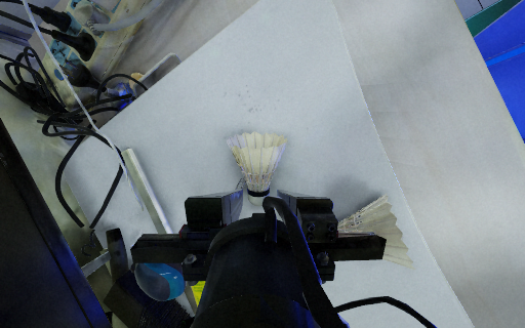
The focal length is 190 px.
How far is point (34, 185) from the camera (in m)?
0.20
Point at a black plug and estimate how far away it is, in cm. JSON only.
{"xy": [80, 43], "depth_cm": 27.6}
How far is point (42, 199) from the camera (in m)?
0.20
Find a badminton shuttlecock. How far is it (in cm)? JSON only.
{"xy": [249, 152], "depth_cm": 16.7}
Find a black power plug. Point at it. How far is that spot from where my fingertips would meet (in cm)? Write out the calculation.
Where the fingertips would meet: pixel (260, 192), depth ≈ 21.1 cm
Black power plug: pixel (84, 74), depth ≈ 27.5 cm
Ahead = object depth - fingertip depth = 27.5 - 21.1 = 6.4 cm
Right of the fingertips ≈ -26.2 cm
Down from the fingertips ≈ -16.5 cm
Distance = √(ahead² + right² + down²) = √(6.4² + (-26.2)² + (-16.5)²) = 31.6 cm
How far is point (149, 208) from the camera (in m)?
0.26
